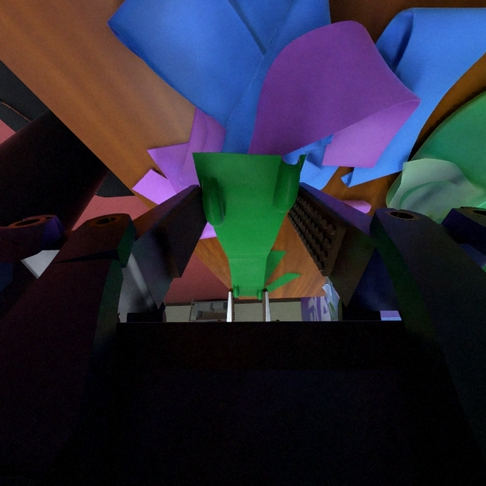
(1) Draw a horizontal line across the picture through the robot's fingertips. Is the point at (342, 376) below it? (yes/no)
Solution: Yes.
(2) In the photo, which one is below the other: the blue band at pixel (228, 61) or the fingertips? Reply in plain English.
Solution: In the photo, the fingertips are below the blue band at pixel (228, 61).
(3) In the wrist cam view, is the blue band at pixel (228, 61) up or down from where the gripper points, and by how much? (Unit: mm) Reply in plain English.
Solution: Should be 75 mm up.
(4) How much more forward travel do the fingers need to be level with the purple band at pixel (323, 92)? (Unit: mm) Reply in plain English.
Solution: Roughly 31 mm.
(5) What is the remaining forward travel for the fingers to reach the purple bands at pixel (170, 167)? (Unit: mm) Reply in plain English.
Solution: Around 109 mm forward.
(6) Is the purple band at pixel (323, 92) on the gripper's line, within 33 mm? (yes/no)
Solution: no
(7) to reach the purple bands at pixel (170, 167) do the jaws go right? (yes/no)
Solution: no
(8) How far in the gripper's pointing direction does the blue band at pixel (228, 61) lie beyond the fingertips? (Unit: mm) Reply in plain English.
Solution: About 53 mm.
